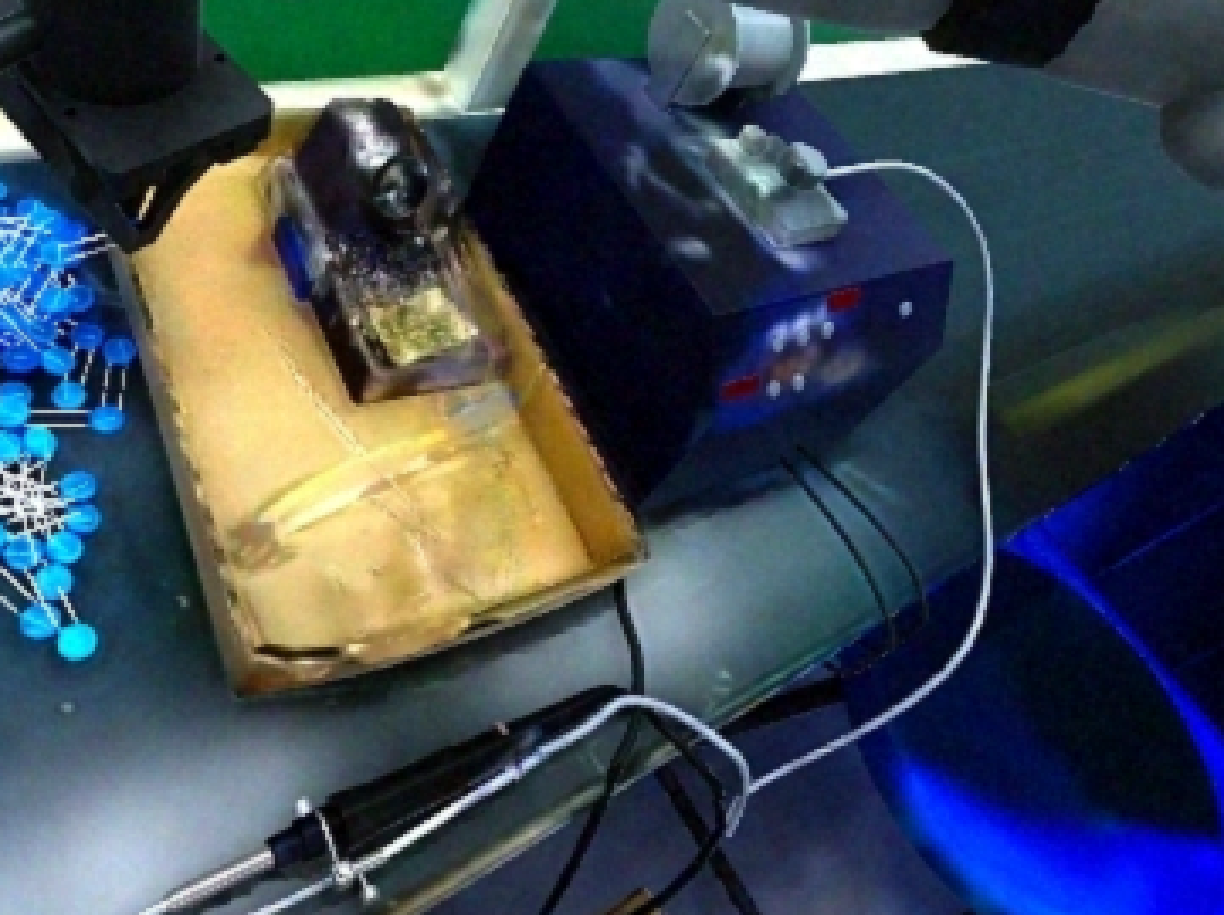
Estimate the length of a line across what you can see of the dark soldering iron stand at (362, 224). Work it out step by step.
Real size ≈ 15.2 cm
Edge pixels: (318, 117), (433, 392)
Size in pixels = sqrt((433 - 318)^2 + (392 - 117)^2) = 298 px
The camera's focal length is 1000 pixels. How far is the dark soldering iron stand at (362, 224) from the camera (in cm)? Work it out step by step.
Distance from the camera = focal length * real size / size in pixels = 1000 * 15.2 / 298 = 51.0 cm
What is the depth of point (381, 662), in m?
0.376
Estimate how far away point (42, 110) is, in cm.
34.3
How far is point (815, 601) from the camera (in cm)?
50.2
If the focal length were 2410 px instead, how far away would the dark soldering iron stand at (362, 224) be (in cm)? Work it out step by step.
Distance from the camera = focal length * real size / size in pixels = 2410 * 15.2 / 298 = 122.9 cm
